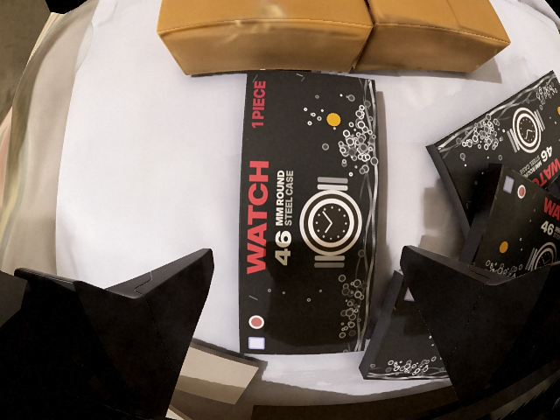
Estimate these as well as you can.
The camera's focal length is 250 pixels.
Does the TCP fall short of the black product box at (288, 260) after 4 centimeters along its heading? no
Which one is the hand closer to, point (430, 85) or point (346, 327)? point (346, 327)
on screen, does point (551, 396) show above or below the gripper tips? below
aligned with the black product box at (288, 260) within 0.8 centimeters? no
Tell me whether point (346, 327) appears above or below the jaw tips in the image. below
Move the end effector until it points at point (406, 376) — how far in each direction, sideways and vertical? 8.3 centimeters to the right and 11.1 centimeters down
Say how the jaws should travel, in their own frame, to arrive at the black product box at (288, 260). 0.9 centimeters to the left, 1.6 centimeters down and 3.0 centimeters forward
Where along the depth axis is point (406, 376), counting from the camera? 14.7 centimeters
